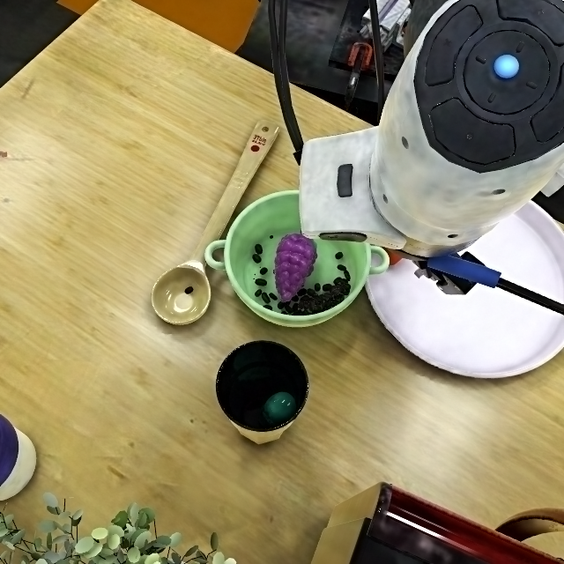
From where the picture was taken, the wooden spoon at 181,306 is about 65.8 cm away.
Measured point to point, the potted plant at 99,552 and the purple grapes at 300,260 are 35.8 cm apart.
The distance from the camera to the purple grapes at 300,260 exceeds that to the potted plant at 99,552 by 27.7 cm.
